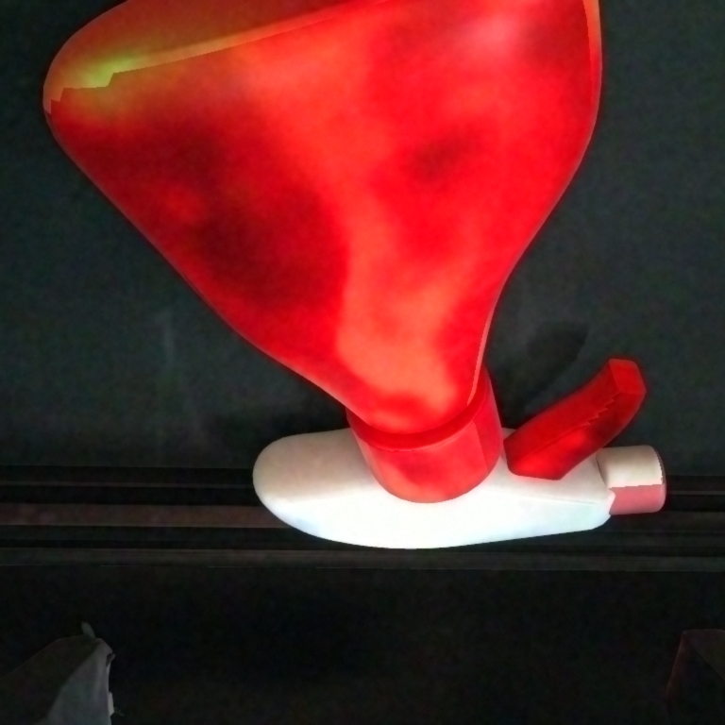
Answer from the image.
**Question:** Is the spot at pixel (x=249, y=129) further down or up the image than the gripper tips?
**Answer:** In the image, the spot at pixel (x=249, y=129) appears further up.

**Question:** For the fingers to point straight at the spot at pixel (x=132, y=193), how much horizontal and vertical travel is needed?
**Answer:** Move 1.5 in to the left and 1.8 in up.

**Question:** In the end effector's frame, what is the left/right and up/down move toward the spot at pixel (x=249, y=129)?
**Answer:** Translate 0.7 in to the left and 2.2 in up.

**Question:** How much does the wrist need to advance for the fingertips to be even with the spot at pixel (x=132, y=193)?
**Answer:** 2.0 in along the approach axis.

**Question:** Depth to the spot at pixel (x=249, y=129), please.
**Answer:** I'd say 4.4 in.

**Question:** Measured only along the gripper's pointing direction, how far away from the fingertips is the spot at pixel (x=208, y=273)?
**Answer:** 2.2 in forward.

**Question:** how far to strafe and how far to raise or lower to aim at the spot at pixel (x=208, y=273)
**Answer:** That's 1.1 in to the left and 1.2 in up.

